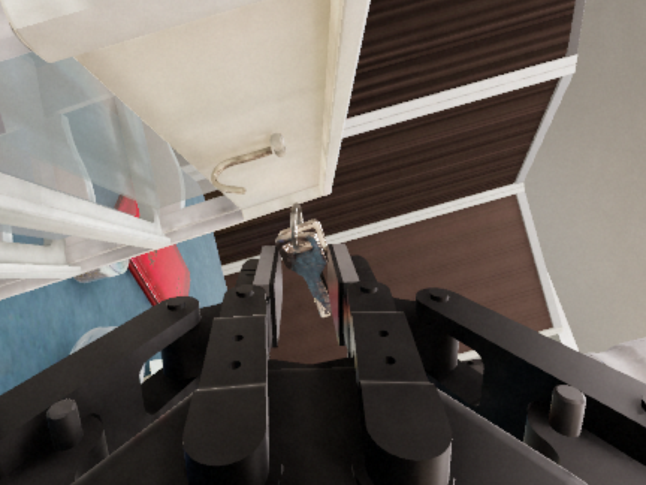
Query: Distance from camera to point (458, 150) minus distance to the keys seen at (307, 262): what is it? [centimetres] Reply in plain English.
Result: Point (458, 150) is farther by 106.5cm.
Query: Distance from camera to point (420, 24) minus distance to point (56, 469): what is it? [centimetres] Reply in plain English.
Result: Point (420, 24) is farther by 83.2cm.
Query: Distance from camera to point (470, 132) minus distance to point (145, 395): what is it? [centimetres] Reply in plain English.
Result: Point (470, 132) is farther by 106.1cm.
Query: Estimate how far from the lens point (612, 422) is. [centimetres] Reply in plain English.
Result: Depth: 7.6cm.
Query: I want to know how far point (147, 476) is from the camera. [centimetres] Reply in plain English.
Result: The camera is 6.2cm from point (147, 476).
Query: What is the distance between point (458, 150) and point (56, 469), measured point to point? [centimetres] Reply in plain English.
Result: About 127.1cm.
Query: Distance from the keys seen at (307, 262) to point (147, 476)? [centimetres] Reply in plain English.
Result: I'd say 9.7cm.
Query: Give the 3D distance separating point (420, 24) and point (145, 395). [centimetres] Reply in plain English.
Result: It's about 99.9cm.
